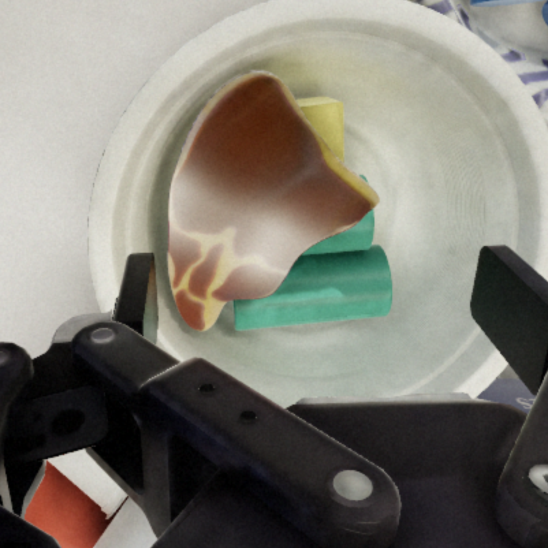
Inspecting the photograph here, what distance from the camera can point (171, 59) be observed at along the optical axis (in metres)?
0.175

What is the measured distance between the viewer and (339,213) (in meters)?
0.208

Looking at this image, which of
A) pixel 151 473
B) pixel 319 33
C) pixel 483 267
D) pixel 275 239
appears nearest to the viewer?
pixel 151 473

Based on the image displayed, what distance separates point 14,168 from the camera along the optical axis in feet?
0.783

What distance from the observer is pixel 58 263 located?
0.252 metres

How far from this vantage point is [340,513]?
0.074 m

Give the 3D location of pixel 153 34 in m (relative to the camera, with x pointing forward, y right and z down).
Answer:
(0.229, -0.047, -0.093)

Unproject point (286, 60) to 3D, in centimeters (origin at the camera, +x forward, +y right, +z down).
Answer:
(20.9, 0.4, -7.4)

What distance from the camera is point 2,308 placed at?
0.837 feet

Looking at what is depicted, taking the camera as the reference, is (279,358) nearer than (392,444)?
No

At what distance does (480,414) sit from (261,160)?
120mm

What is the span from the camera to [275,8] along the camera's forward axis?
0.571 feet

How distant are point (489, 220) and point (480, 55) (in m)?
0.063

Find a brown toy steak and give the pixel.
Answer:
[269,170]

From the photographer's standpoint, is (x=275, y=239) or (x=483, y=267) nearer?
(x=483, y=267)

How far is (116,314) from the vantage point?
125 mm

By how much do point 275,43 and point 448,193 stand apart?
96mm

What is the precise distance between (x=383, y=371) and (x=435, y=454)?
148 mm
